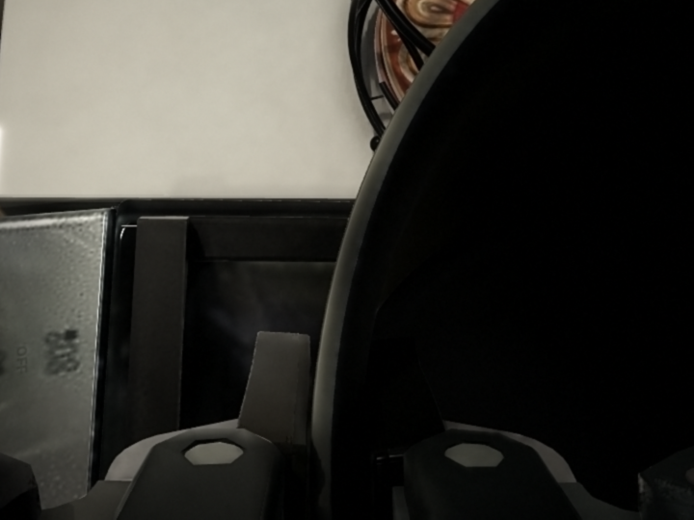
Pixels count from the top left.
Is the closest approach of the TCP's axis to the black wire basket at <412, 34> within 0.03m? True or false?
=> false
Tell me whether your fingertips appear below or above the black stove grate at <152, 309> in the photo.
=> below
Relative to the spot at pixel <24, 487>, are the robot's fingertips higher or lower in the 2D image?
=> higher
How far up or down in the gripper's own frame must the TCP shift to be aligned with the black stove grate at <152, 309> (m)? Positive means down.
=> 0.022
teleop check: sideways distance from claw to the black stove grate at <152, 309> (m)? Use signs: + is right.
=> -0.050
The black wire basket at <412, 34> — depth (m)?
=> 0.216
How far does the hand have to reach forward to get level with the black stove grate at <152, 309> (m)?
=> 0.127
